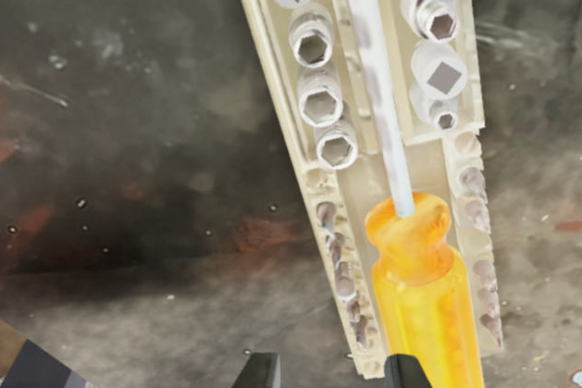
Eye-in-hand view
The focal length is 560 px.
Q: Fingertips to the orange screwdriver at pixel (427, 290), what's the distance?
A: Roughly 7.2 cm.
Q: does the gripper need to shift left to line up with the spot at pixel (256, 6)
Reply YES or NO.
A: YES
Q: depth from camera for the socket at (311, 33)
A: It's about 13.4 cm away.
Q: To grab the spot at pixel (442, 156), do I steer left or right?
A: Confirmed: right.
Q: Determine how far the end effector tips are from the spot at pixel (306, 131).
A: 9.0 cm, roughly.
